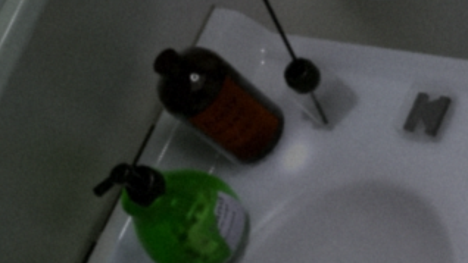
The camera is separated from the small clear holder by 1.2m.
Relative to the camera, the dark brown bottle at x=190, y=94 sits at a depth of 1.2m.
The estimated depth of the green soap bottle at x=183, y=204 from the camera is 1.2m.
